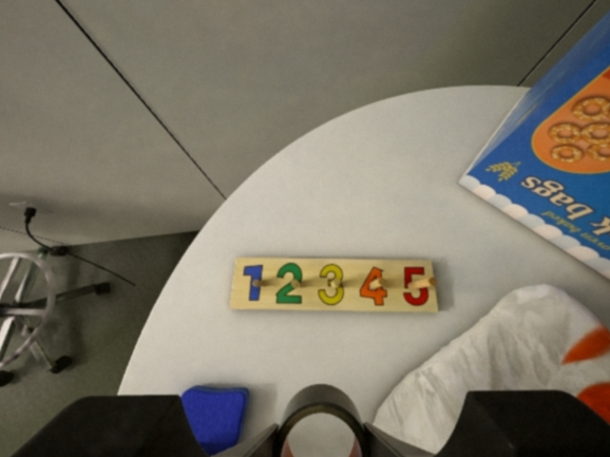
Lateral shift needed to align the end effector with the wooden peg toy at pixel (269, 291)?
Left 5.2 centimeters
End effector frame, image vertical: up or down toward the wooden peg toy at pixel (269, 291)?
Up
How far away from the viewer does the wooden peg toy at pixel (269, 291) sit?
25.8 centimeters
